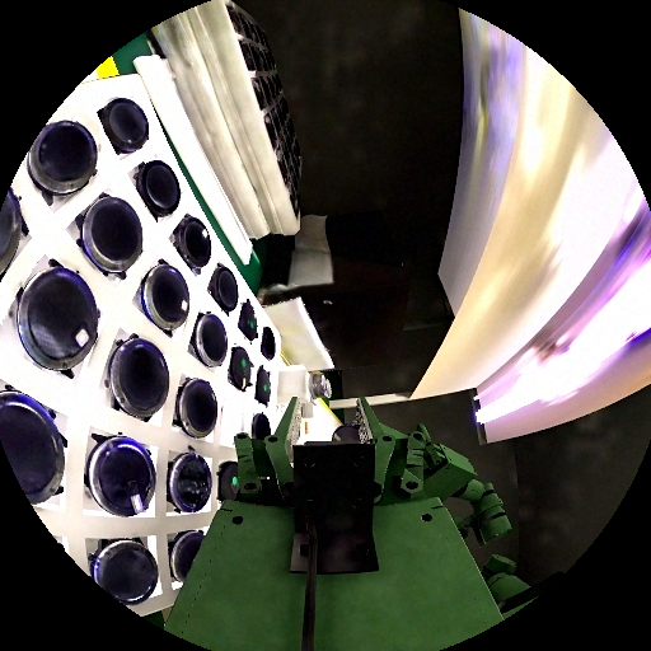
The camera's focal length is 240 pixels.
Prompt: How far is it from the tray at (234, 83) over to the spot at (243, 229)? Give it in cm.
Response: About 25.9 cm

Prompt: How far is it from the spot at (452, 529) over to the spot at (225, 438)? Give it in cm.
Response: About 22.1 cm

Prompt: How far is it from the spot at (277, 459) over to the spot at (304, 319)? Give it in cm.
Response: About 36.4 cm

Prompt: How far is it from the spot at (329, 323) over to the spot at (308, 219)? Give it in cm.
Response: About 30.2 cm

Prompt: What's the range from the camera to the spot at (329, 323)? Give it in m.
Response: About 0.489 m

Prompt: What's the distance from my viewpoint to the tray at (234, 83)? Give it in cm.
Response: About 17.1 cm

